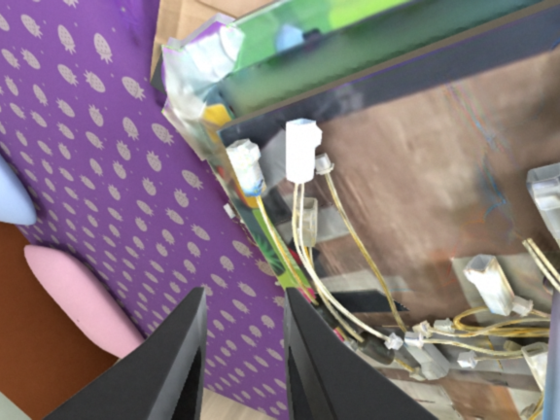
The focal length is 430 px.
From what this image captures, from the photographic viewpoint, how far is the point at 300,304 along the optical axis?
99mm

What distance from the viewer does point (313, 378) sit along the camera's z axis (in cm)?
7.2

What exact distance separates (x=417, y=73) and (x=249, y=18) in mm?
84

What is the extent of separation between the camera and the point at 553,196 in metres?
0.15

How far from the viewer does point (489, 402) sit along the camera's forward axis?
0.25 m

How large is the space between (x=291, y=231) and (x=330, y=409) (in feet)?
0.58

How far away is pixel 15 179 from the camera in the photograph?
3.779 feet

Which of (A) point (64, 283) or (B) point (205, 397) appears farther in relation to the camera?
(B) point (205, 397)

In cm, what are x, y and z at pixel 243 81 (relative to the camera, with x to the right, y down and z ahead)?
(-1.9, -6.6, 22.2)

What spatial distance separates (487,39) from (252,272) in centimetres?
76.2

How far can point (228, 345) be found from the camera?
1.18 metres

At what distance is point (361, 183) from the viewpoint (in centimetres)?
19.7

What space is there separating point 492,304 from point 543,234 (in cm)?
3.8

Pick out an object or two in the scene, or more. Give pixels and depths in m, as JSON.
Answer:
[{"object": "white wire connector", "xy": [302, 172], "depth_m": 0.185}]

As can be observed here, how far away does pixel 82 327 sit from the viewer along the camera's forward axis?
5.007ft

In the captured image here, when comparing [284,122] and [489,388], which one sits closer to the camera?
[284,122]

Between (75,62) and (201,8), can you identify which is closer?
(201,8)

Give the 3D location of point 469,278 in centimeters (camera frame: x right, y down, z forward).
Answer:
(8.2, 3.0, 19.5)
